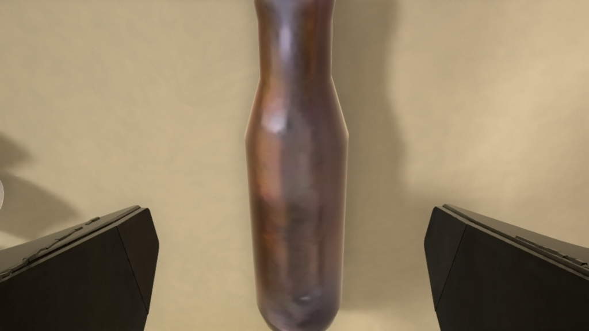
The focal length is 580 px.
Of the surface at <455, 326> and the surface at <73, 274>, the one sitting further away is the surface at <455, 326>.
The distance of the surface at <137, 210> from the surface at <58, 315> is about 1.4 in.
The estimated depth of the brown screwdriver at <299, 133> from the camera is 4.1 in.
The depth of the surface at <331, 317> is 5.3 in.
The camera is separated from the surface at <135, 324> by 3.7 in.
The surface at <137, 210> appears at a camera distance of 3.9 in.
